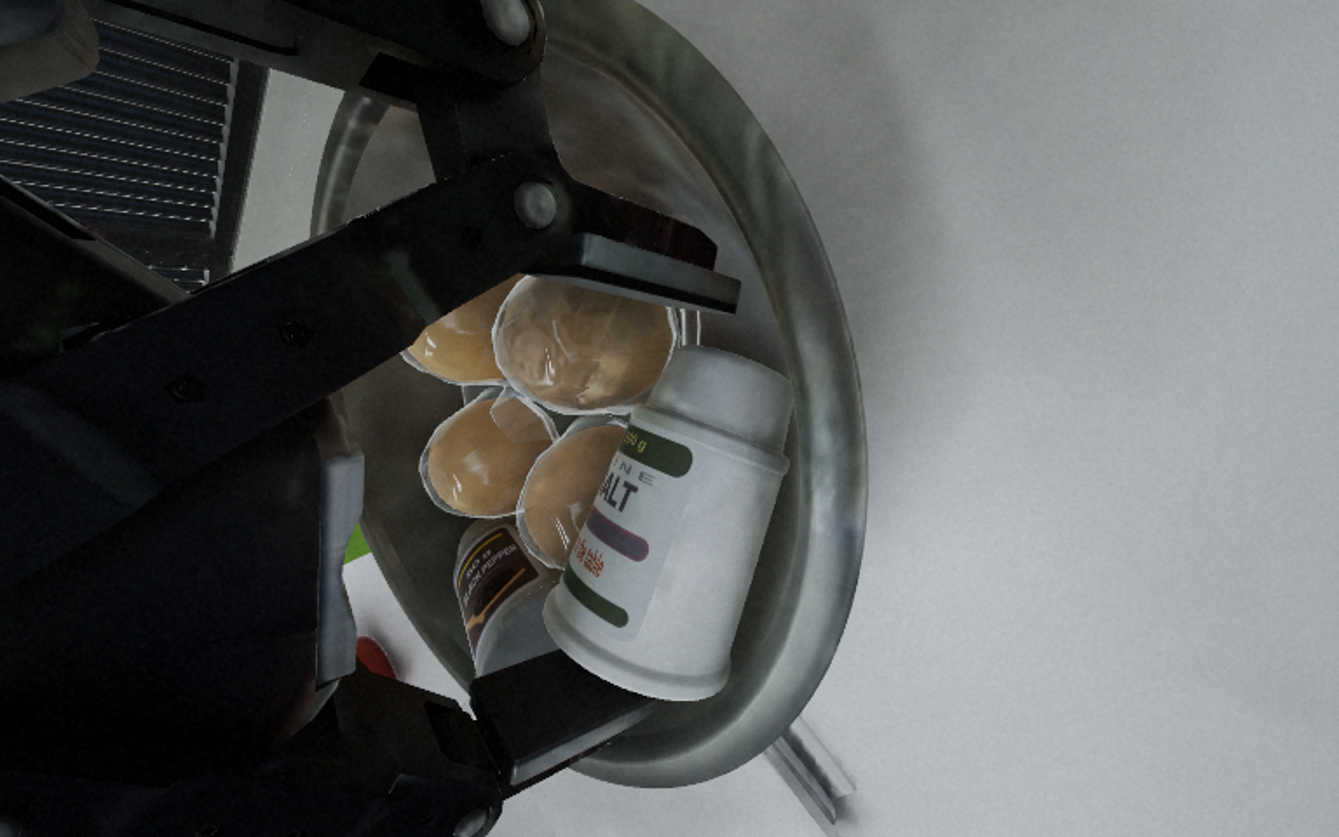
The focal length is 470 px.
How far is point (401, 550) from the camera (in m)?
0.183
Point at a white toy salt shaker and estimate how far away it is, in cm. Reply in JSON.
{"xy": [712, 412], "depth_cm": 9.4}
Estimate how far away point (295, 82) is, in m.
0.228
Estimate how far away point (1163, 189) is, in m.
0.099
